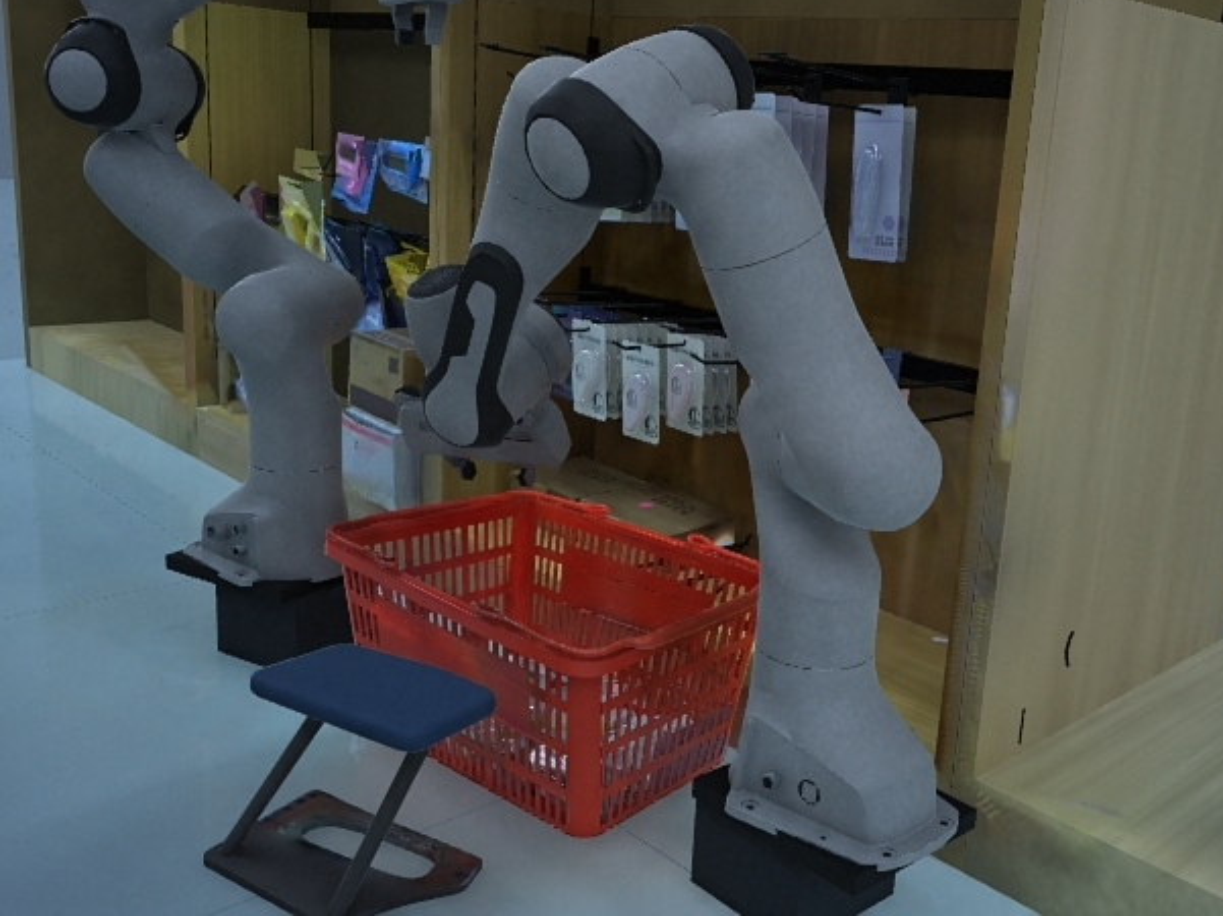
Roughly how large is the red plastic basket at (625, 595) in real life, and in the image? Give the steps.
Physical size ~ 45.4 cm
Edge pixels: (348, 608), (736, 709)
Size in pixels = sqrt((736 - 348)**2 + (709 - 608)**2) = 401 px
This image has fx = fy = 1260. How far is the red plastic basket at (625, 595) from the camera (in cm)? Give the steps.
Depth = focal length * physical size / size in pixels = 1260 * 45.4 / 401 = 142.7 cm
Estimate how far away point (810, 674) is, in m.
1.114
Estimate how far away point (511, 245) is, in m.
1.151
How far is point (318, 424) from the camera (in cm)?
156.1
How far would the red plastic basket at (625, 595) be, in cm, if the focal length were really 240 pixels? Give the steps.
Depth = focal length * physical size / size in pixels = 240 * 45.4 / 401 = 27.2 cm
